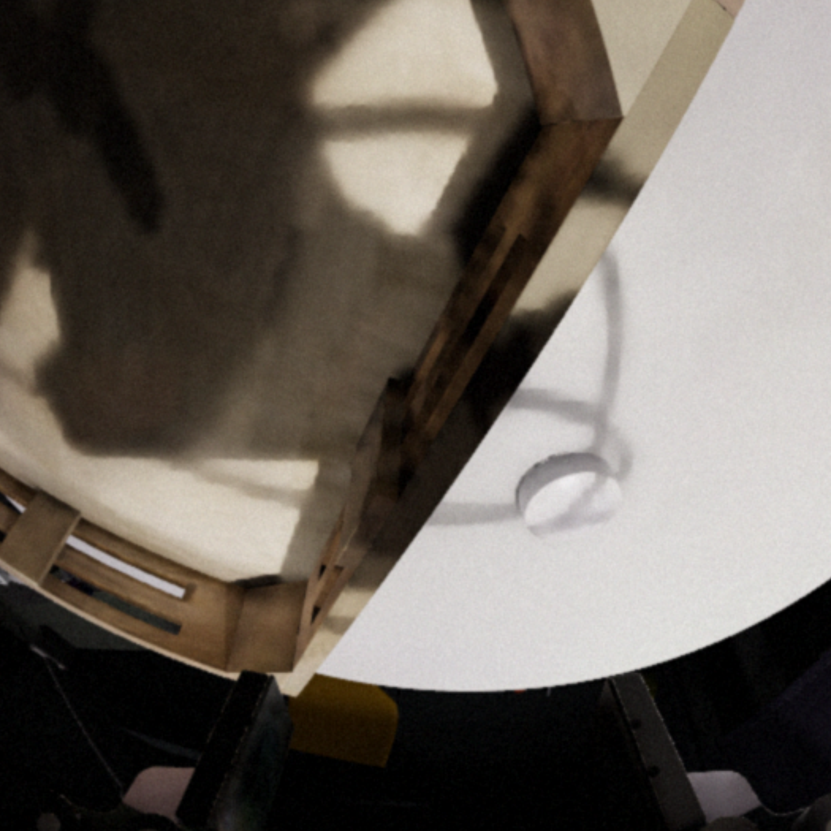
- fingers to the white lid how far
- About 94 mm.
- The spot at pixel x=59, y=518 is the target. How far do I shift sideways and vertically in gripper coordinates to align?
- 197 mm left, 17 mm down.
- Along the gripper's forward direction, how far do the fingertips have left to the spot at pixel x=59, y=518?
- About 73 mm.
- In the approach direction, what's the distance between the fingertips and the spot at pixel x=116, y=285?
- About 52 mm.
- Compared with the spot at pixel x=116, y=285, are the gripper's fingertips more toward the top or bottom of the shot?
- Bottom.
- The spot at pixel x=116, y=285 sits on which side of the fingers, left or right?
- Left.
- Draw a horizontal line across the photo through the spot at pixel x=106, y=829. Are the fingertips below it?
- No.
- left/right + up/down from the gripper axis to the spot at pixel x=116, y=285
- 105 mm left, 90 mm up.
